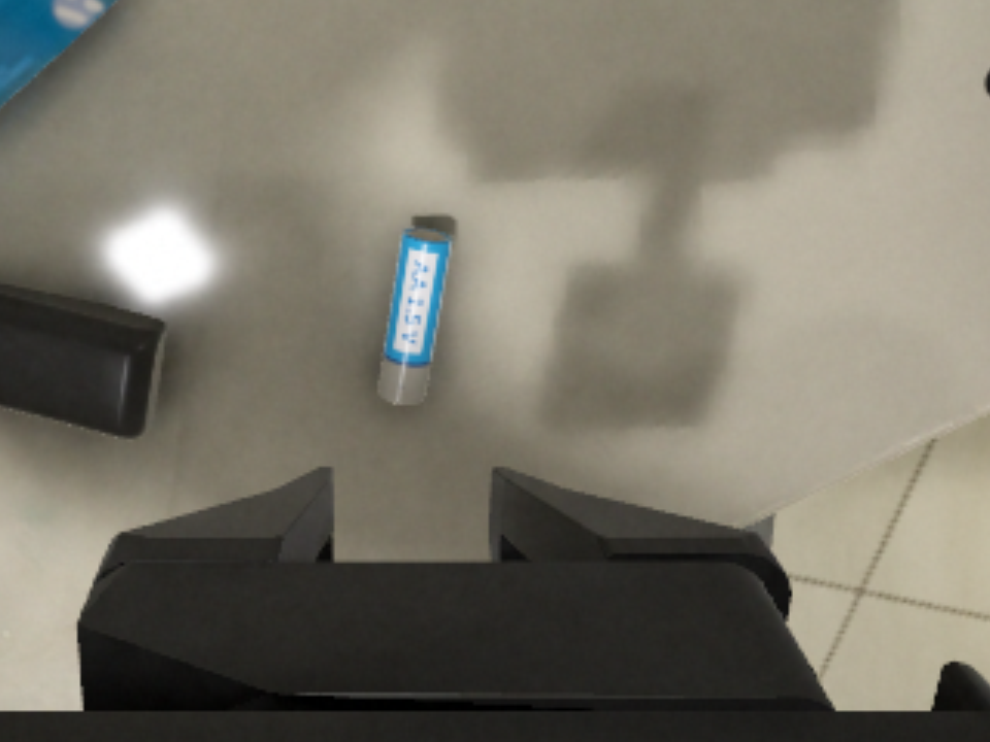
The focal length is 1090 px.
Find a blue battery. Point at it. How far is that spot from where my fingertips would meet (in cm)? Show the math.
Where the fingertips would meet: at (411, 500), depth ≈ 19.5 cm
Blue battery: at (419, 282), depth ≈ 29.7 cm
Ahead = object depth - fingertip depth = 29.7 - 19.5 = 10.2 cm
Right of the fingertips ≈ 0.6 cm
Down from the fingertips ≈ -4.8 cm
Straight-line distance = sqrt(ahead^2 + right^2 + down^2) = sqrt(10.2^2 + 0.6^2 + (-4.8)^2) = 11.3 cm
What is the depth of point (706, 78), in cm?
28.8
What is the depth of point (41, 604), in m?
0.358
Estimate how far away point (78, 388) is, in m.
0.307
